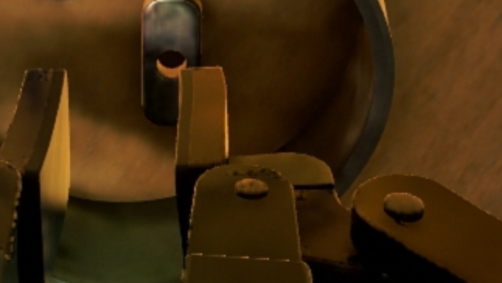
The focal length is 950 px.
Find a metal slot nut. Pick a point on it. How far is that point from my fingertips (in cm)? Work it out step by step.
Where the fingertips would meet: at (127, 121), depth: about 16.1 cm
Metal slot nut: at (170, 10), depth: about 17.2 cm
Ahead = object depth - fingertip depth = 17.2 - 16.1 = 1.1 cm
Right of the fingertips: about 0.7 cm
Down from the fingertips: about -2.0 cm
Straight-line distance = sqrt(ahead^2 + right^2 + down^2) = sqrt(1.1^2 + 0.7^2 + (-2.0)^2) = 2.4 cm
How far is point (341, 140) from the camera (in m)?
0.171
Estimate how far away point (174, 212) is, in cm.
19.0
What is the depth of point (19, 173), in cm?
11.9
